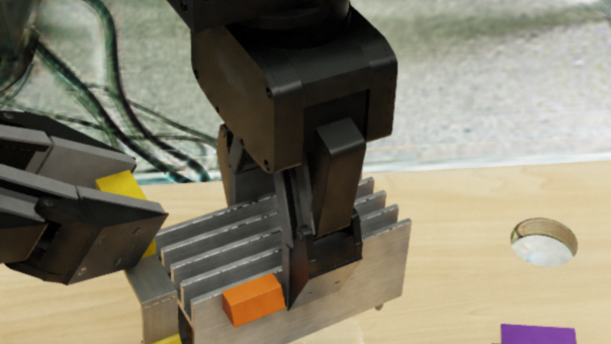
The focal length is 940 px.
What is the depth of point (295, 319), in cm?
43.7
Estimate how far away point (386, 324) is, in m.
0.64
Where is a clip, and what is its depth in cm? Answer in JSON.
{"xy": [161, 306], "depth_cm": 36.1}
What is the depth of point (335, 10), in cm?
35.4
